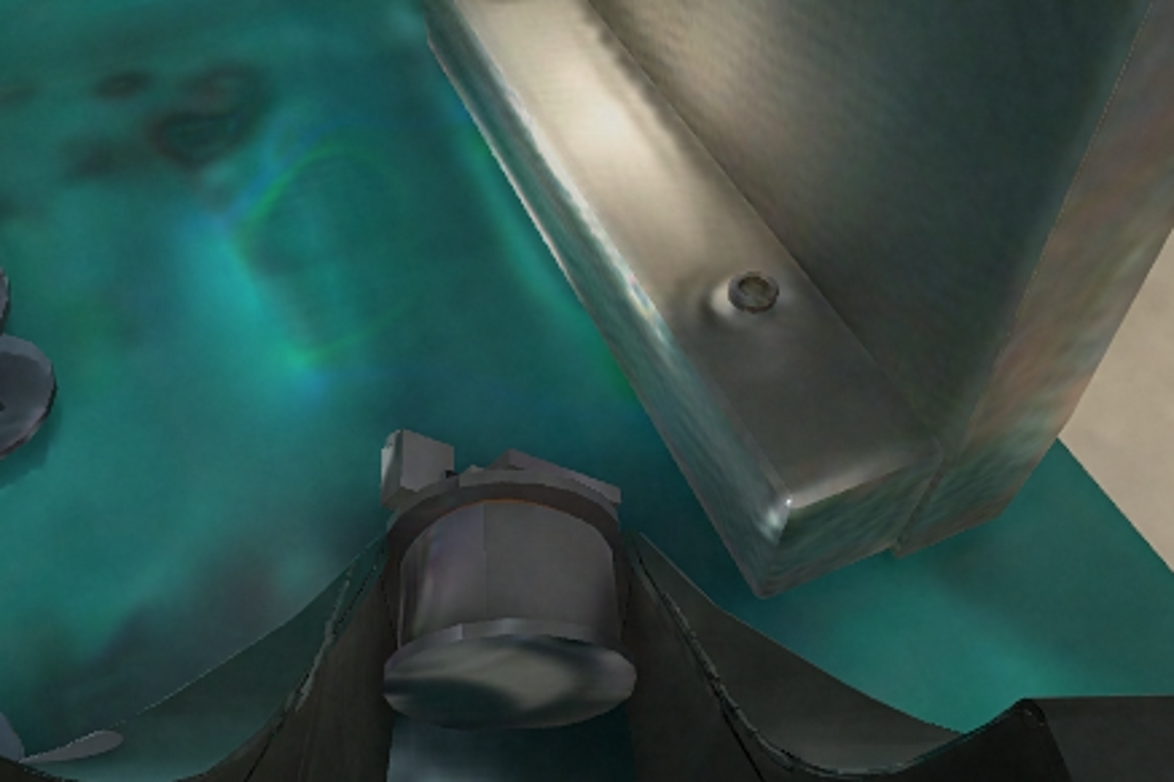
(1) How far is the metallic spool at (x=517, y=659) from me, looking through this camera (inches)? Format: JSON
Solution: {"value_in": 4.9}
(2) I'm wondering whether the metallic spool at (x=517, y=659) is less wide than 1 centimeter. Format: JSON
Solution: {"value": false}
